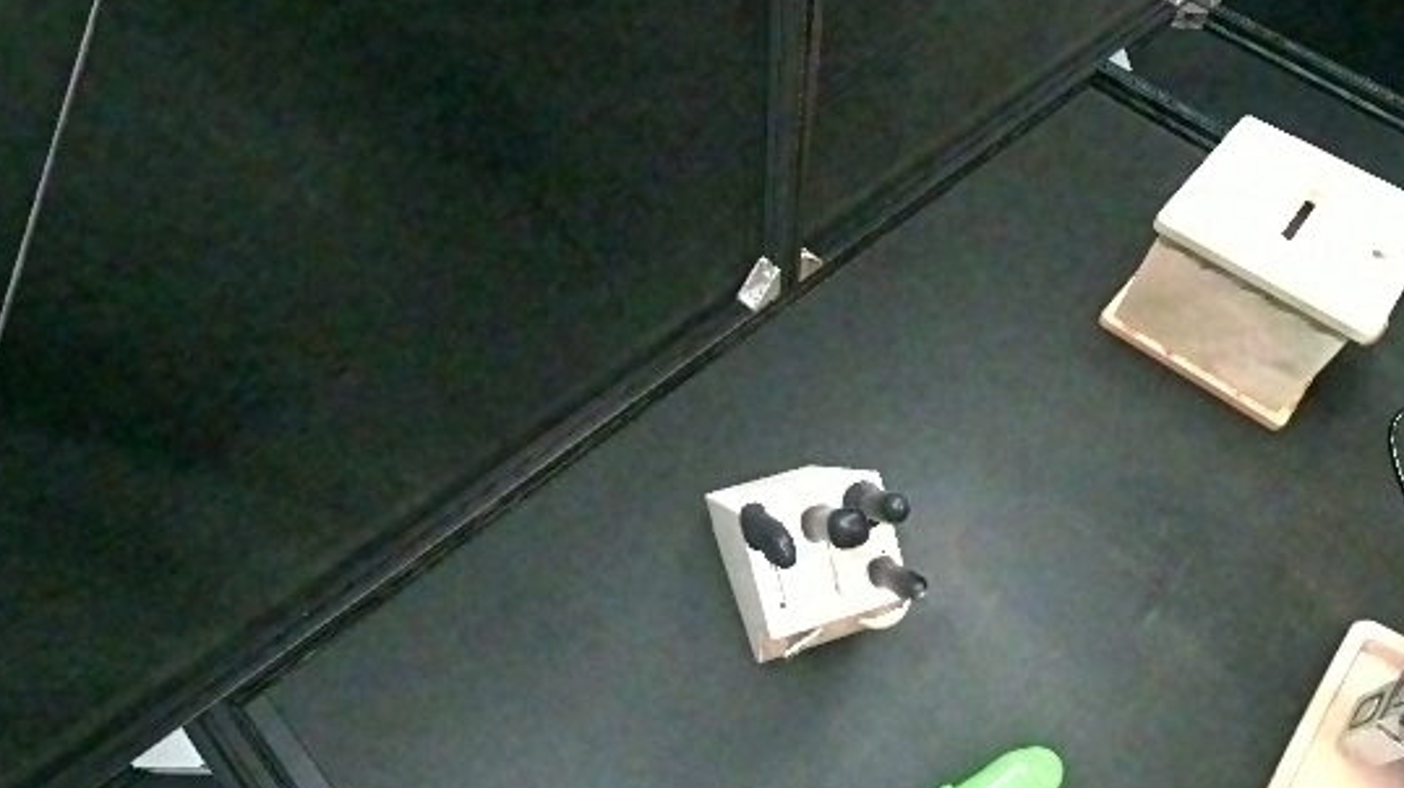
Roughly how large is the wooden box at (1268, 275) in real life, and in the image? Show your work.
Actual size ≈ 18.3 cm
Endpoints: (1205, 390), (1335, 157)
Size in the image = √((1335 - 1205)² + (390 - 157)²) = 267 px
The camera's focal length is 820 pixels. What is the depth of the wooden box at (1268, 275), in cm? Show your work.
Distance from the camera = focal length · actual size / size in the image = 820 · 18.3 / 267 = 56.2 cm
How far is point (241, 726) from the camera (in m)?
0.432
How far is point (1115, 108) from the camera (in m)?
0.773
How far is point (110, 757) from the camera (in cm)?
42.0
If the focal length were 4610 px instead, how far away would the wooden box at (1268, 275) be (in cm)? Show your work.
Distance from the camera = focal length · actual size / size in the image = 4610 · 18.3 / 267 = 316.0 cm
